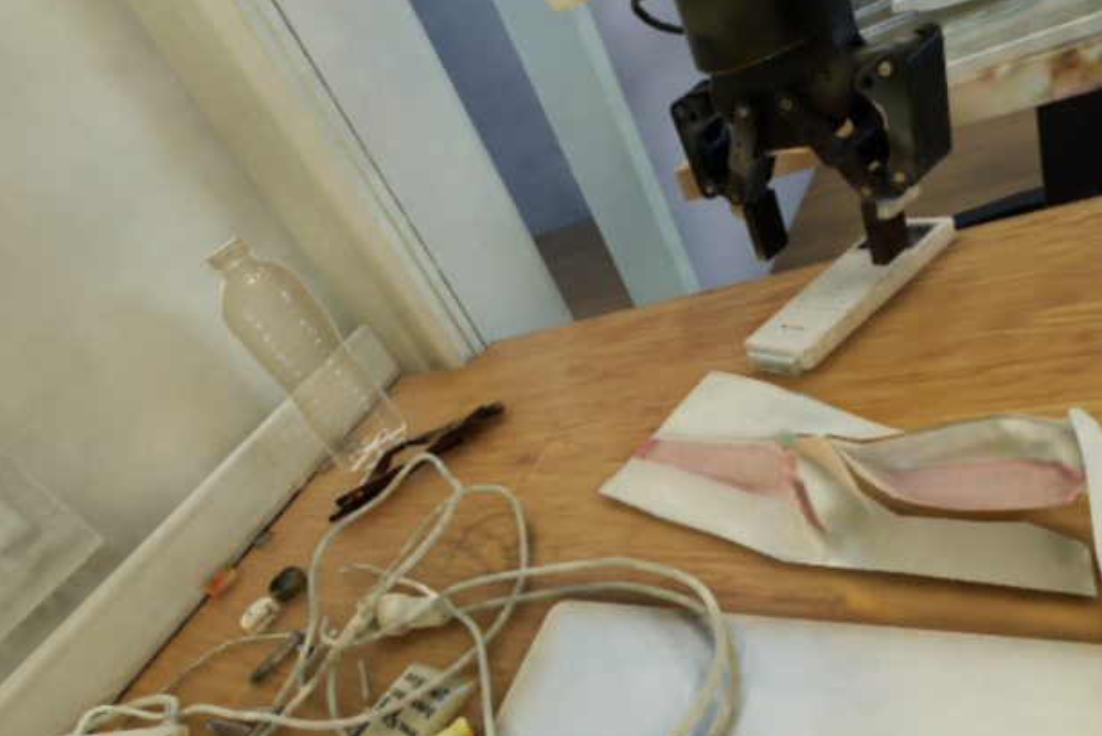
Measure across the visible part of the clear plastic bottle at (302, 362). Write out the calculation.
Physical span ≈ 6.0 cm
Endpoints: (277, 384), (339, 333)
Span in pixels = √((339 - 277)² + (384 - 333)²) = 80 px
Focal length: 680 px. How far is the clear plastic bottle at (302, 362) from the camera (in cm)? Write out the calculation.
Distance from the camera = focal length × physical span / span in pixels = 680 × 6.0 / 80 = 51.0 cm
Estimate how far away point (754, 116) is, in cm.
34.5
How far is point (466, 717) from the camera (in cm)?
30.5
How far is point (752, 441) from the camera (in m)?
0.327
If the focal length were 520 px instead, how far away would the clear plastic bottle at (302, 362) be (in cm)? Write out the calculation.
Distance from the camera = focal length × physical span / span in pixels = 520 × 6.0 / 80 = 39.0 cm
